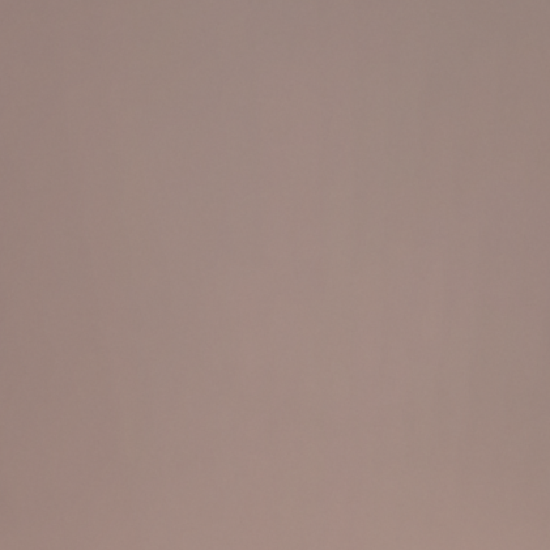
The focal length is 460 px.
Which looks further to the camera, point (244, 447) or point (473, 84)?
point (244, 447)

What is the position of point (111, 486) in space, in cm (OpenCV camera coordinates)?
(-2.1, 2.7, 6.9)

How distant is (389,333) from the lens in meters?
0.071

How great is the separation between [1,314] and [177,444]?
3.6 cm

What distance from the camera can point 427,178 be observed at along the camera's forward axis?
58 millimetres

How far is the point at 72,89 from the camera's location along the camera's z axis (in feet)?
0.154

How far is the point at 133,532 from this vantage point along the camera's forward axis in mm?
75

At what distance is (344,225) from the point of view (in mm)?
65

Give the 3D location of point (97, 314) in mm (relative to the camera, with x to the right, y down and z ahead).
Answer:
(-20, 4, 58)

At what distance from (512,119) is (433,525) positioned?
0.233ft

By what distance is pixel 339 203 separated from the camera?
0.063m

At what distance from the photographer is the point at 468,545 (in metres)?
0.081

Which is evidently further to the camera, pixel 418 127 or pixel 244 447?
pixel 244 447

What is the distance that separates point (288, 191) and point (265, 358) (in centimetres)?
2.7

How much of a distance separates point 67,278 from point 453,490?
0.221ft

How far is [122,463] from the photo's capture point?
6.9cm

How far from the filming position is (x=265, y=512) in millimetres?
90

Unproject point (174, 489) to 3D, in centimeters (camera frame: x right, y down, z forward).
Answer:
(-1.4, 3.1, 7.8)
